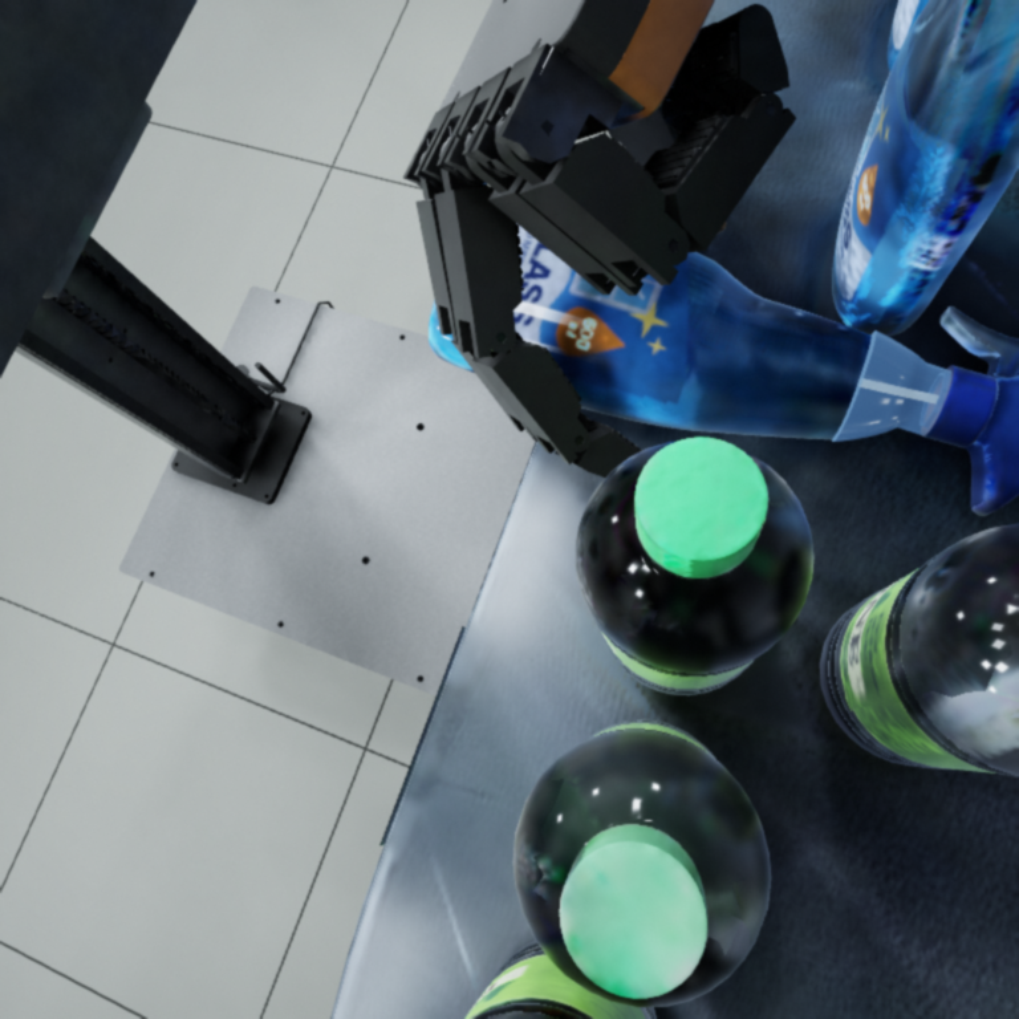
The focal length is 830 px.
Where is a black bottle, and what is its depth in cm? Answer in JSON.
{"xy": [630, 905], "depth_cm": 17.2}
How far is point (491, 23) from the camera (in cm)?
30.8
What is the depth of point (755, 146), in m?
0.25
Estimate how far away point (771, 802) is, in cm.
34.8
